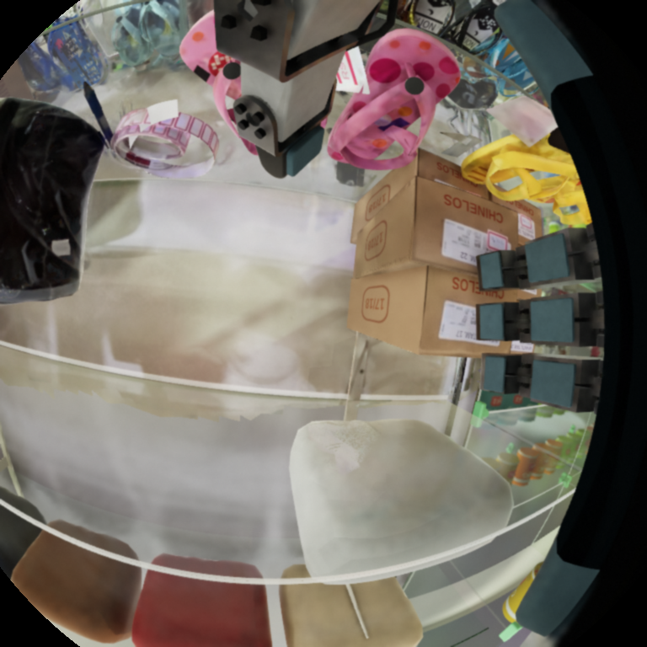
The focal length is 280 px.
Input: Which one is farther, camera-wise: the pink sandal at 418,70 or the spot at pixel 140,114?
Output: The spot at pixel 140,114
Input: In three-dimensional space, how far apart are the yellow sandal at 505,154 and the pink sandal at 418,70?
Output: Roughly 9.8 centimetres
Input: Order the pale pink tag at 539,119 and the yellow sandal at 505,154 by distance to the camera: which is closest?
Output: The pale pink tag
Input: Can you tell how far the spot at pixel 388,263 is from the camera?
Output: Roughly 21.2 centimetres
